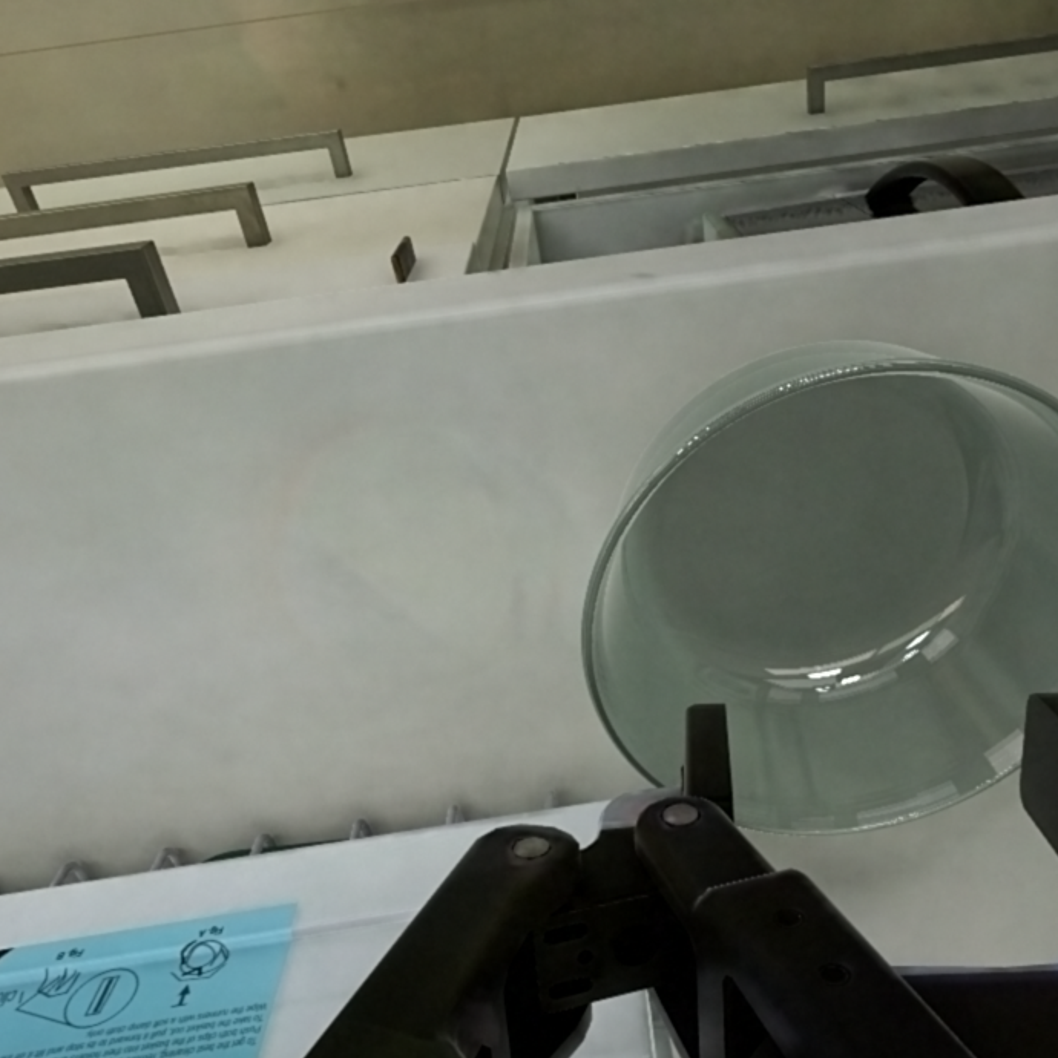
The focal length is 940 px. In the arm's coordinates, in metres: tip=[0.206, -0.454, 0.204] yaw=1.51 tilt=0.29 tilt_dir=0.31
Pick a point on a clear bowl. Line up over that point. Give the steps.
Clear bowl: pixel (887, 647)
Where the gripper would land: (743, 444)
Error right in the image ≈ 0.051 m
Error up in the image ≈ -0.078 m
Image right, in the arm's axes = (cos(yaw), sin(yaw)) = (cos(1.51), sin(1.51)) = (0.061, 0.998)
Image up, in the arm's axes = (-sin(yaw), cos(yaw)) = (-0.998, 0.061)
Move = error right · image right + error up · image up = 0.051 · (0.061, 0.998) + (-0.078) · (-0.998, 0.061) = (0.081, 0.046) m
Target = tip + move = (0.206, -0.454) + (0.081, 0.046) = (0.287, -0.408) m
Distance to move = √(0.081² + 0.046²) = 0.093 m
Lined up before moving (within 0.02 m)? 0.093 ≥ 0.02, so no
